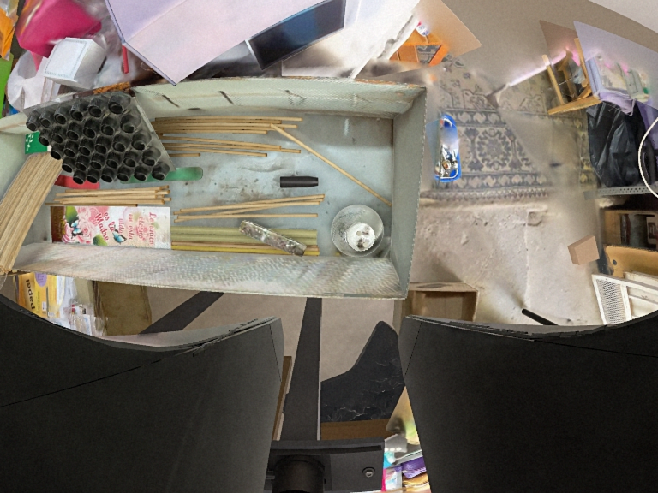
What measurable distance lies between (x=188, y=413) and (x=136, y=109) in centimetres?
26.5

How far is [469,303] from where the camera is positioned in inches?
53.73

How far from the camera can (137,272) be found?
0.240m

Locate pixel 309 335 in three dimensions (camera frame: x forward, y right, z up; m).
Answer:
(0.804, -0.048, -0.223)

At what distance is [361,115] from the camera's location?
0.922 ft

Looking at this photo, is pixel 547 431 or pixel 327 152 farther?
pixel 327 152

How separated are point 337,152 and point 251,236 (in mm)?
108

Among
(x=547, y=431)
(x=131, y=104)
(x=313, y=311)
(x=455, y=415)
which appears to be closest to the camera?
(x=547, y=431)

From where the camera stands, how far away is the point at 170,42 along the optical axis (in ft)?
0.466

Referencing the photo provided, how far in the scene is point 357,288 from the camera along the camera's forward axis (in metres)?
0.236

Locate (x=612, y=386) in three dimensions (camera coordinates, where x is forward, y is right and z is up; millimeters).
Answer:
(20, 25, -12)

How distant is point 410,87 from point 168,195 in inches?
9.51

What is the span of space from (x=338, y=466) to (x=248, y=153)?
37.6cm

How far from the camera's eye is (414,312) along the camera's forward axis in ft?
4.769

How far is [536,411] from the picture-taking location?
3.0 centimetres

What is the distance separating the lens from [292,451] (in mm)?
355

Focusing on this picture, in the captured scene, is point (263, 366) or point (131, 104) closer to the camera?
point (263, 366)
